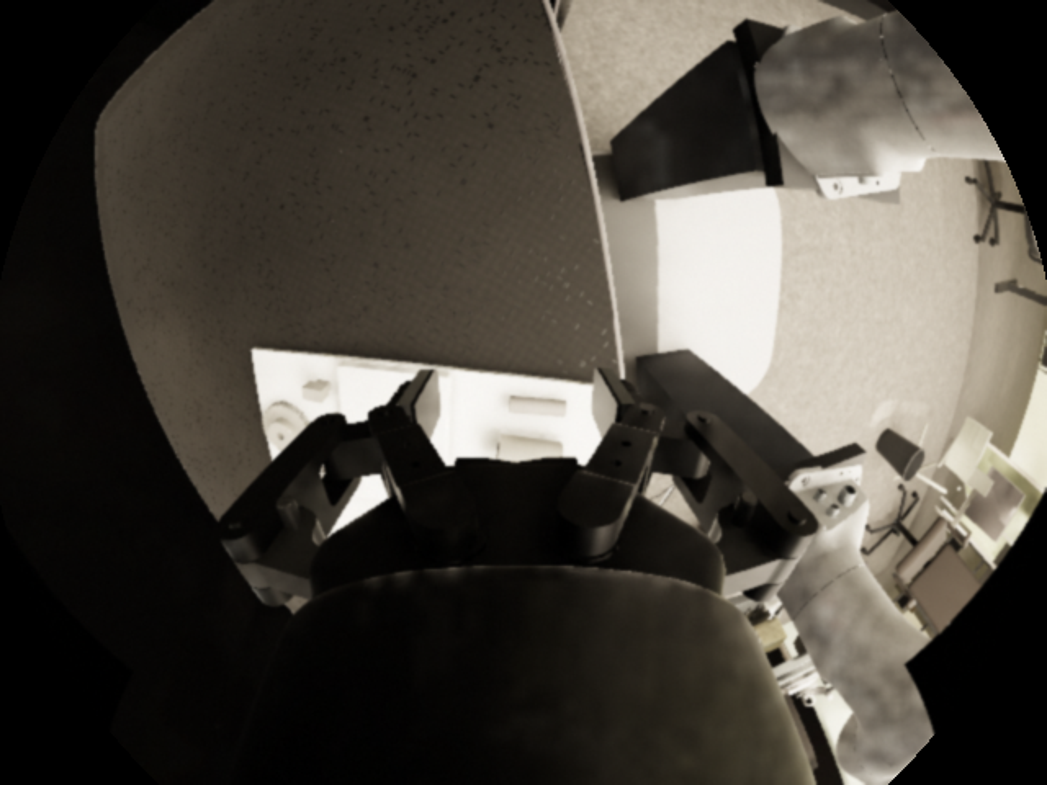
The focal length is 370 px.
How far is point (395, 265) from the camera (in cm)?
28.6
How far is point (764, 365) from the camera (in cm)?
86.2
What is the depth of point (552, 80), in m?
0.22
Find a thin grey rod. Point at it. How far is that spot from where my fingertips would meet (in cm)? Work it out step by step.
Where the fingertips would meet: pixel (516, 389), depth ~ 15.6 cm
Thin grey rod: pixel (516, 404), depth ~ 31.7 cm
Ahead = object depth - fingertip depth = 31.7 - 15.6 = 16.1 cm
Right of the fingertips ~ -0.3 cm
Down from the fingertips ~ 1.2 cm
Straight-line distance = sqrt(ahead**2 + right**2 + down**2) = sqrt(16.1**2 + (-0.3)**2 + 1.2**2) = 16.1 cm
